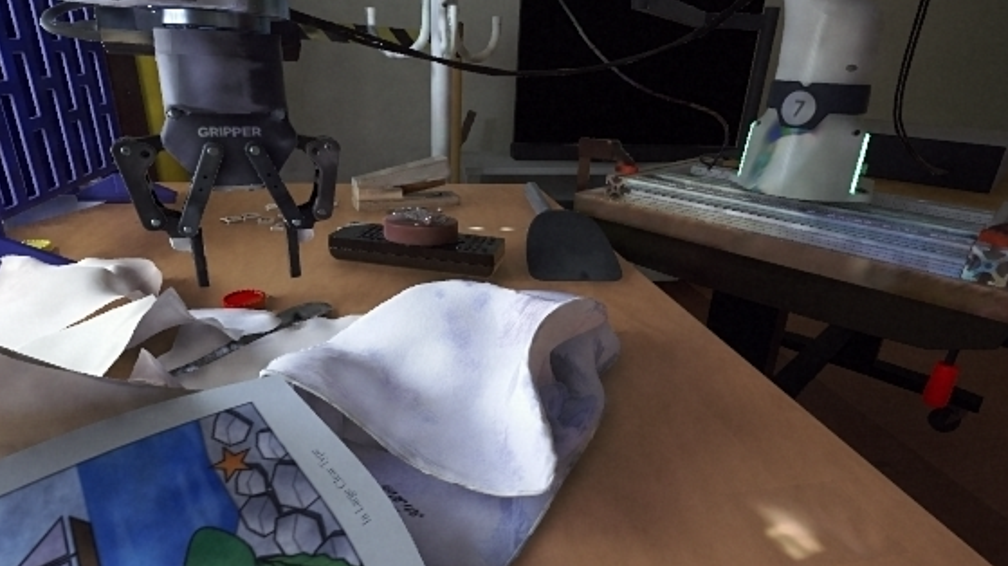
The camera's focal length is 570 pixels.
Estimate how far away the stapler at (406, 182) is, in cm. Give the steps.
Actual size ≈ 11.9 cm
Edge pixels: (353, 186), (444, 180)
Size in the image = √((444 - 353)² + (186 - 180)²) = 91 px
Depth = focal length × actual size / size in the image = 570 × 11.9 / 91 = 74.5 cm
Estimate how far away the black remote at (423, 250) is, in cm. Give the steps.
Actual size ≈ 16.3 cm
Edge pixels: (328, 239), (502, 259)
Size in the image = √((502 - 328)² + (259 - 239)²) = 175 px
Depth = focal length × actual size / size in the image = 570 × 16.3 / 175 = 53.1 cm
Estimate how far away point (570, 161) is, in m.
2.223
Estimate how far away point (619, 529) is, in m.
0.248
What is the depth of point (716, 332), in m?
0.846
